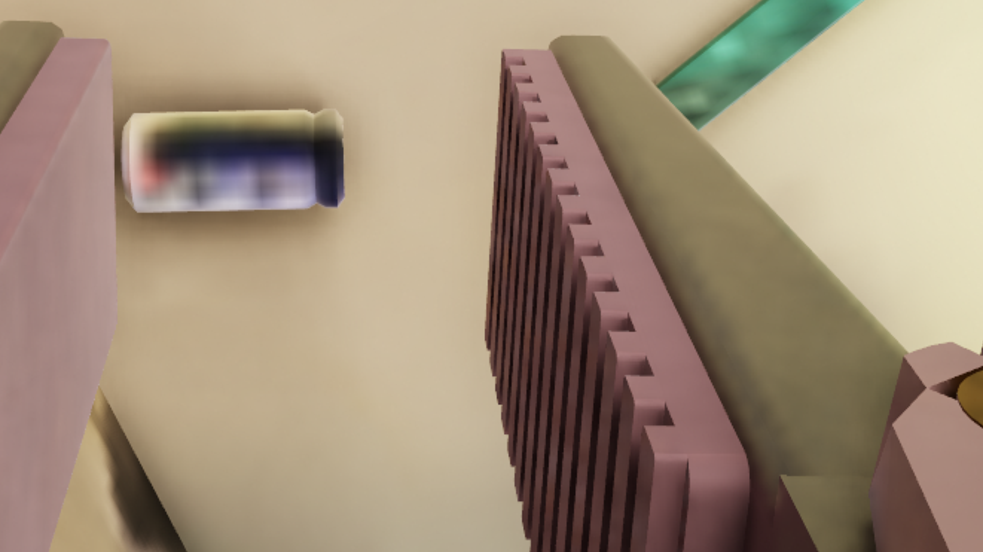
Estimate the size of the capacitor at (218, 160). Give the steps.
Physical span ≈ 1.8 cm
Endpoints: (122, 163), (343, 158)
Span in the image = √((343 - 122)² + (163 - 158)²) = 221 px
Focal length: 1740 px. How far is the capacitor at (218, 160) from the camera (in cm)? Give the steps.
Distance from the camera = focal length · physical span / span in the image = 1740 · 1.8 / 221 = 14.2 cm
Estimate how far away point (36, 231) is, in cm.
8.1
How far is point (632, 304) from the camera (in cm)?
6.8
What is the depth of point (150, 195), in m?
0.145
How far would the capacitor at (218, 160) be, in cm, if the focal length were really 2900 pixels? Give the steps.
Distance from the camera = focal length · physical span / span in the image = 2900 · 1.8 / 221 = 23.6 cm
